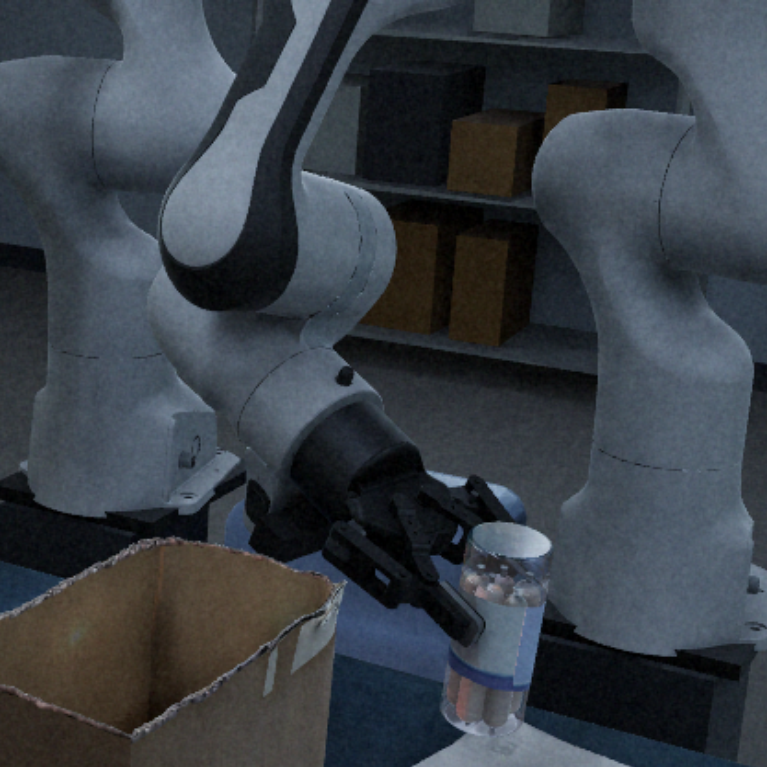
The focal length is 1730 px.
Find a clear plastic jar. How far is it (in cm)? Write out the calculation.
Location: (504, 675)
Endpoints: (449, 647), (533, 662)
Size in pixels = sqrt((533 - 449)^2 + (662 - 647)^2) = 85 px
True size ≈ 5.1 cm
Depth = focal length * true size / size in pixels = 1730 * 5.1 / 85 = 103.8 cm
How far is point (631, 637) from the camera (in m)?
1.282
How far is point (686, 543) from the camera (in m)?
1.267
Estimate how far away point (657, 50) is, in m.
1.187
